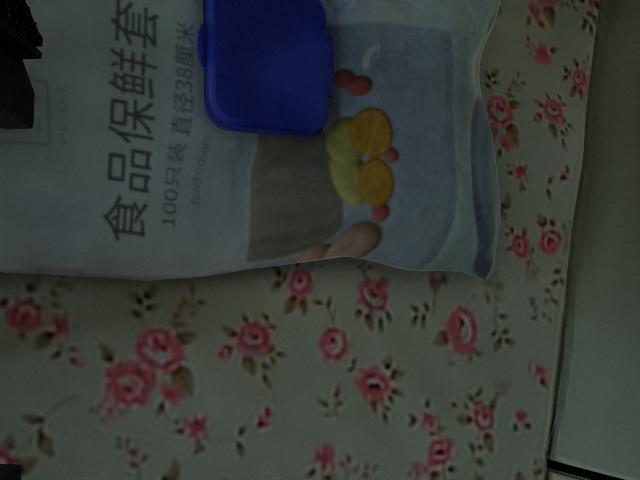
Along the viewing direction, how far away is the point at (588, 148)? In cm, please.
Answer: 49.0
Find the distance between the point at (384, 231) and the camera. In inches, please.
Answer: 13.5
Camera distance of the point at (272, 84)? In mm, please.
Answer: 324
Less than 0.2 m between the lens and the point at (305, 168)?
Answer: No.
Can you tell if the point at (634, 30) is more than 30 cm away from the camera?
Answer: Yes.
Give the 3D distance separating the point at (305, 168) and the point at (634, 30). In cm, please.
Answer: 28.6
